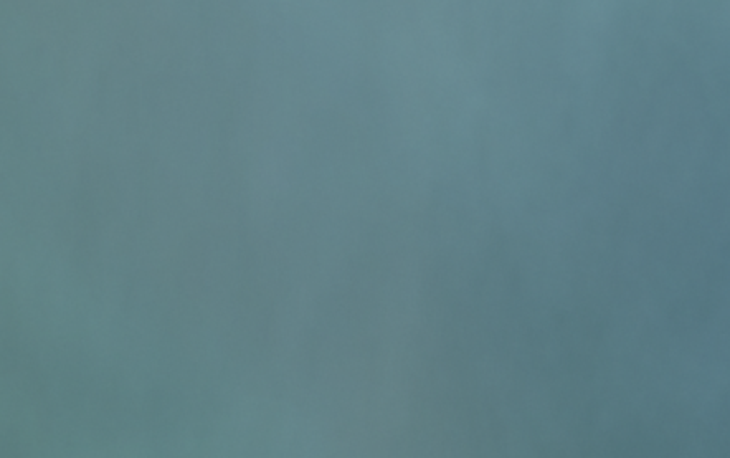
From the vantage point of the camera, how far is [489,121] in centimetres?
11.5

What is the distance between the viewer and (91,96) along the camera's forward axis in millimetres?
119

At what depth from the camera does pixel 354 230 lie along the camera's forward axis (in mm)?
127

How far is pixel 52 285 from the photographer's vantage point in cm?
13.0

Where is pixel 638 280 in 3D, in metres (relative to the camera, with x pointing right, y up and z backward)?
(0.017, -0.003, -0.115)

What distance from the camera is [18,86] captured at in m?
0.117

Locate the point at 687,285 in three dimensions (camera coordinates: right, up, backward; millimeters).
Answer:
(19, -3, -111)

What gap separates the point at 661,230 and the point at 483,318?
19 millimetres

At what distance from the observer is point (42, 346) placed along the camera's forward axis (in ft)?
0.439

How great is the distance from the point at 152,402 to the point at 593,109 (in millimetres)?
48

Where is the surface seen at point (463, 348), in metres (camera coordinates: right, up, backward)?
(0.007, -0.008, -0.130)

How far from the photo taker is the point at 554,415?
128 mm

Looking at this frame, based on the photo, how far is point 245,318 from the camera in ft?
0.443

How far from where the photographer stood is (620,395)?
12.2cm
